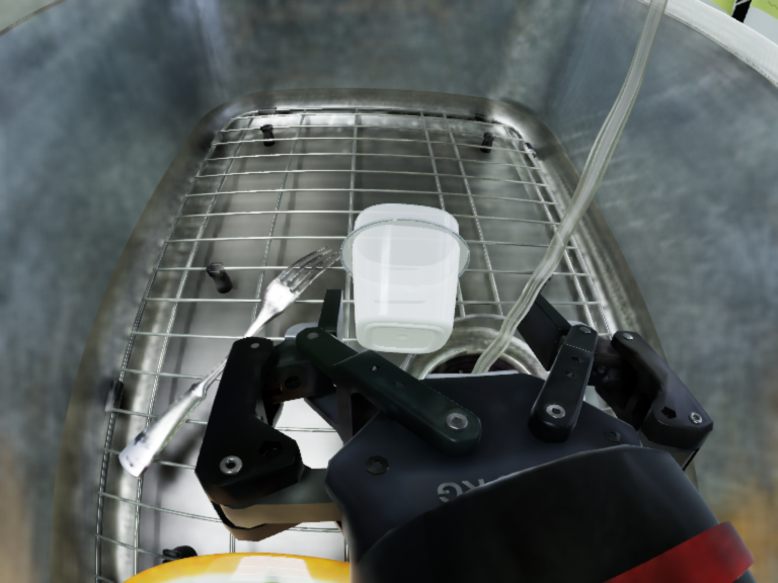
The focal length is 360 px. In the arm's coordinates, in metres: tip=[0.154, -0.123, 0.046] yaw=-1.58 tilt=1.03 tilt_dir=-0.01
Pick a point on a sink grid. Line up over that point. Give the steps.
Sink grid: at (216, 272)
Spot straight below the gripper: (418, 337)
Offset right in the image ≈ -0.135 m
Offset up in the image ≈ 0.047 m
Image right, in the arm's axes = (cos(yaw), sin(yaw)) = (cos(-1.58), sin(-1.58)) = (-0.009, -1.000)
Image up, in the arm's axes = (-sin(yaw), cos(yaw)) = (1.000, -0.009)
Move = offset right · image right + offset up · image up = -0.135 · (-0.009, -1.000) + 0.047 · (1.000, -0.009) = (0.048, 0.135) m
Goal = tip + move = (0.154, -0.123) + (0.048, 0.135) = (0.202, 0.012) m
Distance to move = √(0.048² + 0.135²) = 0.143 m
Lined up before the move (within 0.02 m)? 0.143 ≥ 0.02, so no
